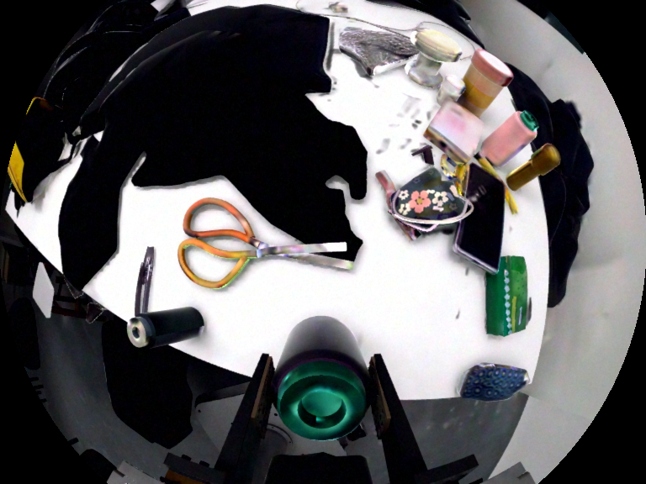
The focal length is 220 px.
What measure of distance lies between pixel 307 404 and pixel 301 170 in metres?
0.236

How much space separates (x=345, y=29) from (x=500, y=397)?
716mm

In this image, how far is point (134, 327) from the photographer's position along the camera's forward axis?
0.139 m

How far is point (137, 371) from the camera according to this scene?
45.2cm

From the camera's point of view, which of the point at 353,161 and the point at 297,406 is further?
the point at 353,161

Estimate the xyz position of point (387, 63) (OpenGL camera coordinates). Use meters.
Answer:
(0.118, 0.328, -0.305)

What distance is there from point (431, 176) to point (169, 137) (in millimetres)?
390

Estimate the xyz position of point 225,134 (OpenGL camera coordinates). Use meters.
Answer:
(-0.136, 0.150, -0.267)

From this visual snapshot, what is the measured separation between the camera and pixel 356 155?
0.267 m

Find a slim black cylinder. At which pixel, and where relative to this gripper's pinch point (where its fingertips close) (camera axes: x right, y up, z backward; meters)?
(173,322), offset (-0.149, -0.002, -0.059)

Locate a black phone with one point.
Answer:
(486, 250)

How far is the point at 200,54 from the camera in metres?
0.289

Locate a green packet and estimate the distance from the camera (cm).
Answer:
(512, 288), 21.5 cm

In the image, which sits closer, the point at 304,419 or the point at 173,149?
the point at 304,419

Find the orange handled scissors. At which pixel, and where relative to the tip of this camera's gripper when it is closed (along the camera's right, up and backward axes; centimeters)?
(290, 253), offset (-3.4, 6.7, -12.1)

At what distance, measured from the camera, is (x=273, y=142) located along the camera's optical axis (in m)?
0.264

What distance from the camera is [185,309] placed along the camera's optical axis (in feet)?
0.710

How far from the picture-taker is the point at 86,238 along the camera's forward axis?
241 millimetres

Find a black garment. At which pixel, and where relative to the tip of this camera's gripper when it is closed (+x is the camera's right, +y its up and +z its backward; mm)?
[163, 117], offset (-286, 304, -165)

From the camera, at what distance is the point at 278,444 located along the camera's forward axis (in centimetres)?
51.3

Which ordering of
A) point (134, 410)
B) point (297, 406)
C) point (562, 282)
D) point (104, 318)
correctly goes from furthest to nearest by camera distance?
point (104, 318) → point (562, 282) → point (134, 410) → point (297, 406)

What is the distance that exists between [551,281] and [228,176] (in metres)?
1.349

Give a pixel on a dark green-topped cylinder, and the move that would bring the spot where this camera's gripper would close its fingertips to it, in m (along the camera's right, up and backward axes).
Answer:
(323, 367), offset (0.001, 0.021, 0.028)
